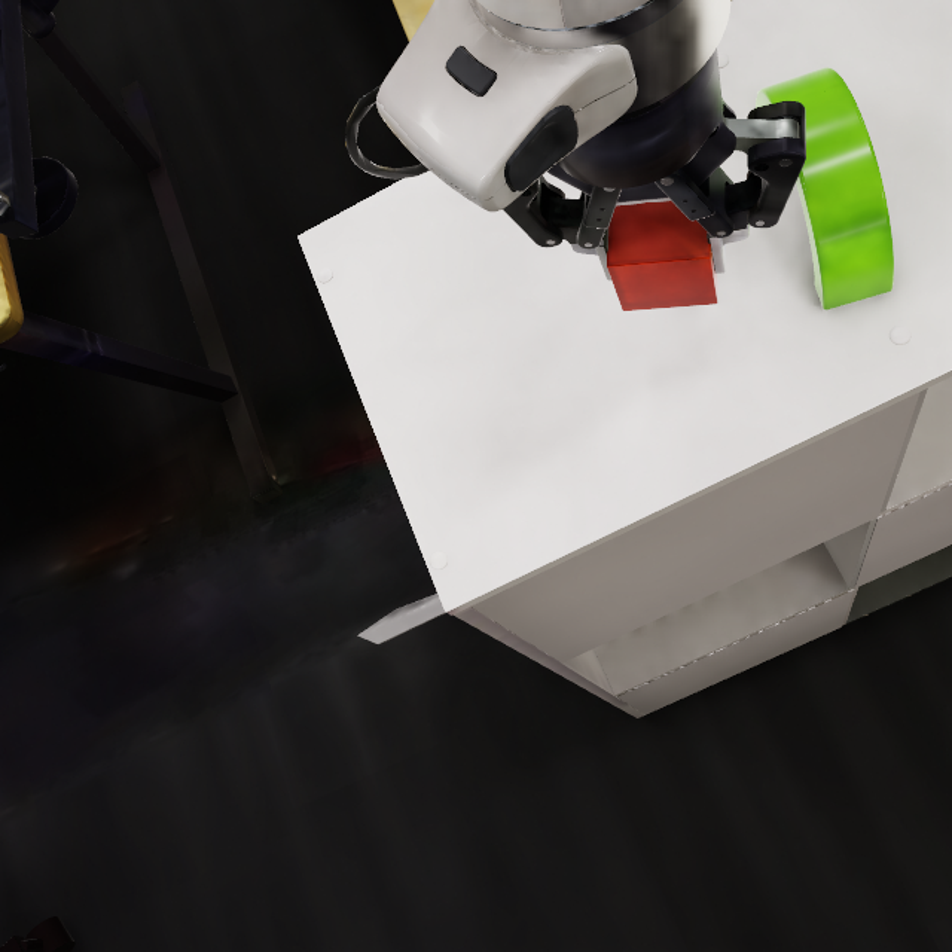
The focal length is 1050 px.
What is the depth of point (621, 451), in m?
0.630
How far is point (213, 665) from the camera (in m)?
1.674
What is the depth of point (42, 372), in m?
1.946
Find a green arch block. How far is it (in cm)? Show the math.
Position in the image: (832, 217)
Edges: (798, 76), (870, 297)
Apparent size = √((870 - 798)² + (297 - 76)²) = 232 px
Real size ≈ 13.4 cm
Depth = focal length · real size / apparent size = 1050 · 13.4 / 232 = 60.6 cm
